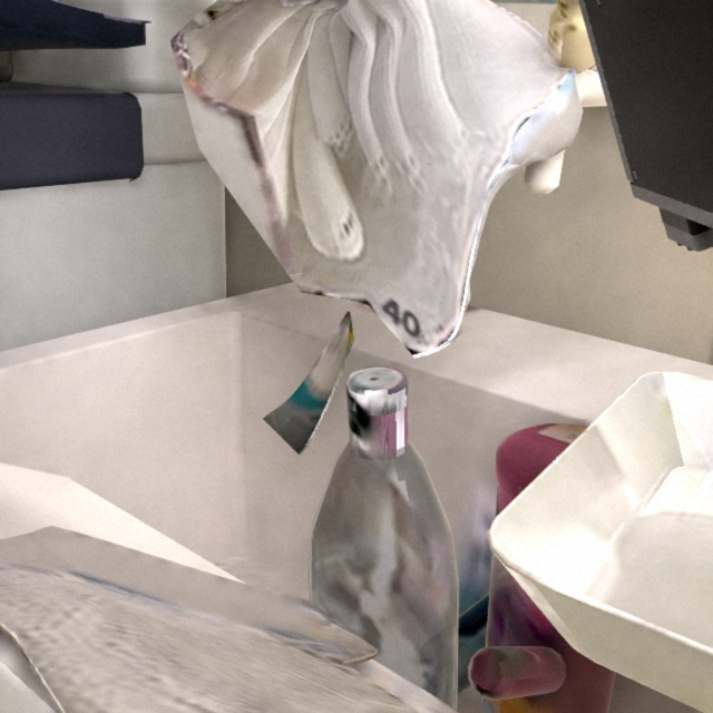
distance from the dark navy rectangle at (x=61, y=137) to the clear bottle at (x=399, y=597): 471mm.
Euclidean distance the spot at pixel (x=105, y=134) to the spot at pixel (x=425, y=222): 358mm.
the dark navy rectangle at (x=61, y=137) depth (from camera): 677mm.
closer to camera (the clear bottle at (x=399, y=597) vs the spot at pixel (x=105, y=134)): The clear bottle at (x=399, y=597).
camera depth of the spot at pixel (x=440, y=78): 476mm.
